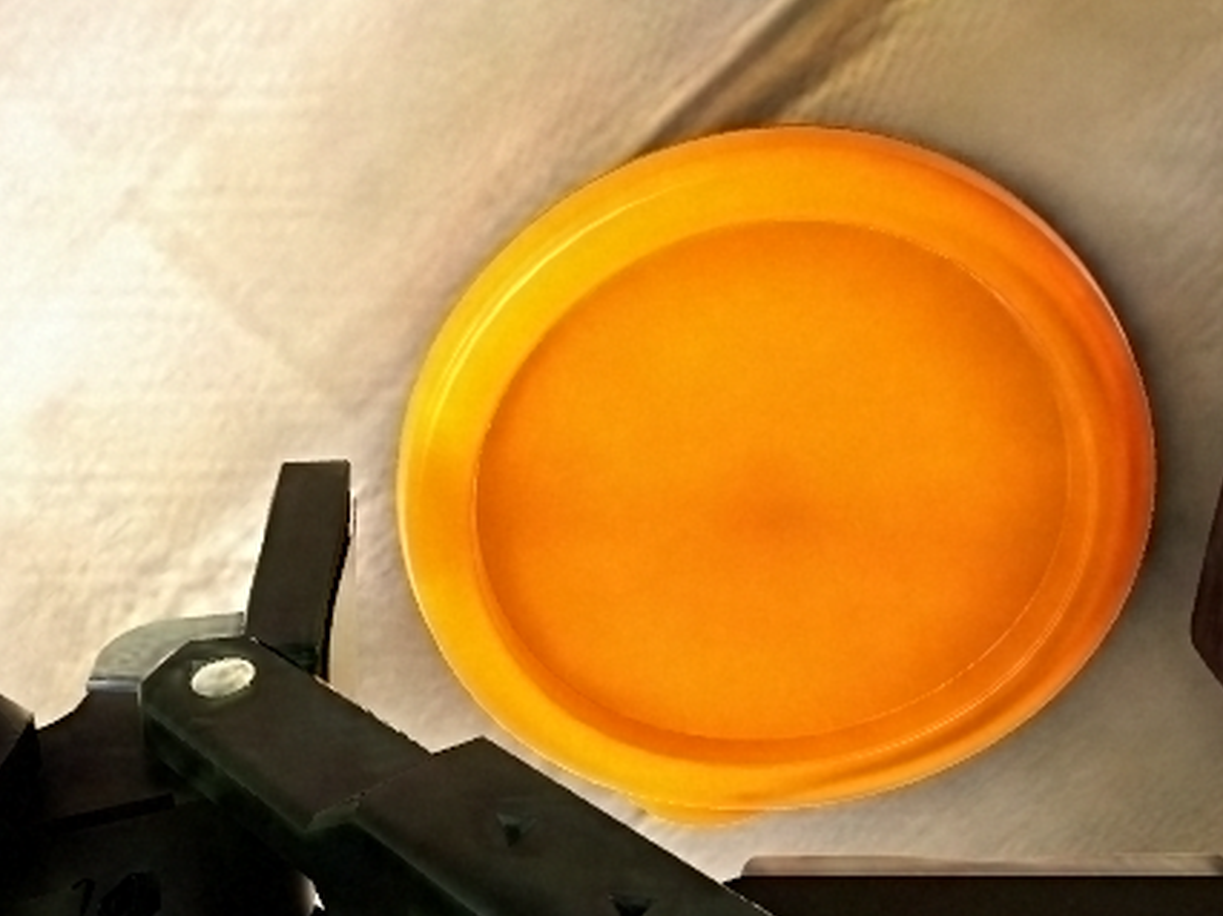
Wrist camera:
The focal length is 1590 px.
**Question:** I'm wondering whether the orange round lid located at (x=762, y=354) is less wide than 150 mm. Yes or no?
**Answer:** yes

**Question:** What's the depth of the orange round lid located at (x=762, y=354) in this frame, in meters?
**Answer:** 0.16 m

